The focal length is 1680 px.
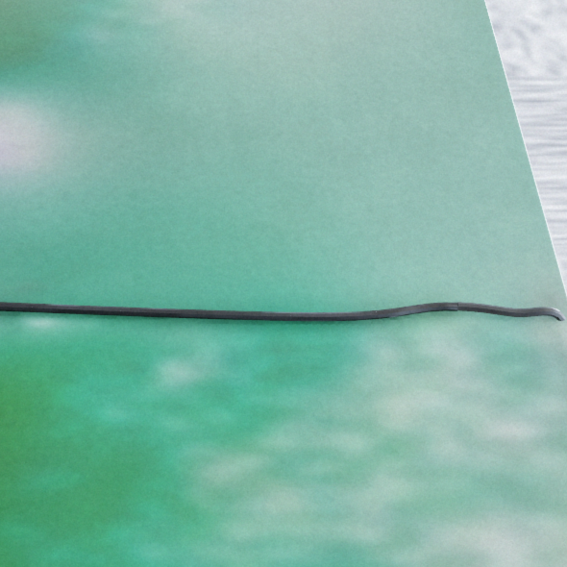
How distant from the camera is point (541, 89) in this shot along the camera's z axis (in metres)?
2.181

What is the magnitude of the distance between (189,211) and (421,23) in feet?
0.658

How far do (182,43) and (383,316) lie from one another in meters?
0.215

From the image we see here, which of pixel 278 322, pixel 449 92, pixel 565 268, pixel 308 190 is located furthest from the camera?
pixel 565 268

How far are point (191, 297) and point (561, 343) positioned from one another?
0.169 m

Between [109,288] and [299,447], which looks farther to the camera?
[109,288]

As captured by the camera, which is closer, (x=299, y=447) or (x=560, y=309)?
(x=299, y=447)

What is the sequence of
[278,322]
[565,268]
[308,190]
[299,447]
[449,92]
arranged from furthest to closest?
1. [565,268]
2. [449,92]
3. [308,190]
4. [278,322]
5. [299,447]

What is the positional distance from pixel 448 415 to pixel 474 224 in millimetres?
122

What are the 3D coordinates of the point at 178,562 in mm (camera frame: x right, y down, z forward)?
(-41, 110, 661)

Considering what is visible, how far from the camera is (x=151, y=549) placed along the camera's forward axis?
665 mm

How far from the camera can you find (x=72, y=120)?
83.8cm

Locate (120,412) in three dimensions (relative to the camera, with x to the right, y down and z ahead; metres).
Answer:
(-0.069, 0.055, 0.711)

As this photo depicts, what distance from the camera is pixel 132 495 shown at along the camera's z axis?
682 mm

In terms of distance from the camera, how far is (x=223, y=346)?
742mm

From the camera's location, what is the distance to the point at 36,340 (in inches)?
28.93

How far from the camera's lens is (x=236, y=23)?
904 millimetres

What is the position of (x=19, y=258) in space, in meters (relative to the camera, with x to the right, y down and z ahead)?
(-0.121, -0.012, 0.769)

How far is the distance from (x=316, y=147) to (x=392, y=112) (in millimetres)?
50

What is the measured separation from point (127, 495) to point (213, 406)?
59 mm

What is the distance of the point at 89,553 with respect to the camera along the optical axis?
66.1 centimetres

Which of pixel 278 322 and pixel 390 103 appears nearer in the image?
pixel 278 322

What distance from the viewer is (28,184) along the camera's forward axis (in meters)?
0.803
